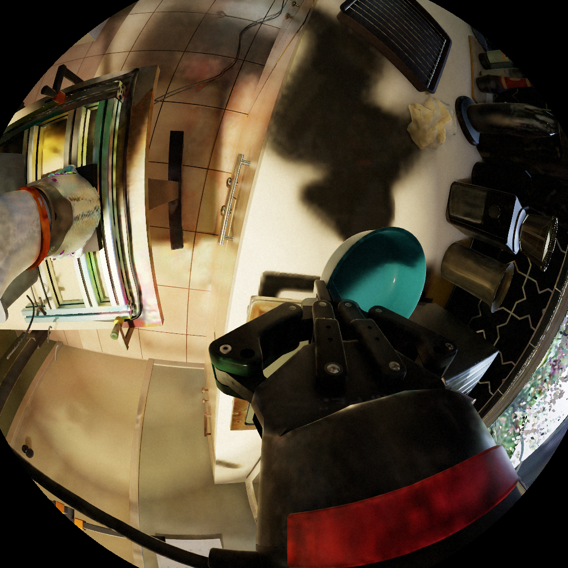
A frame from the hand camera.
### Compared with the coffee grinder at 506,220, is the metallic cylindrical container at 490,273 farther from the camera?
a. Yes b. No
a

### Say how far the metallic cylindrical container at 490,273 is from the coffee grinder at 506,220.
a. 0.131 meters b. 0.186 meters
a

### Guess how far pixel 264,326 is from the lens.
a. 0.103 meters b. 0.214 meters
a

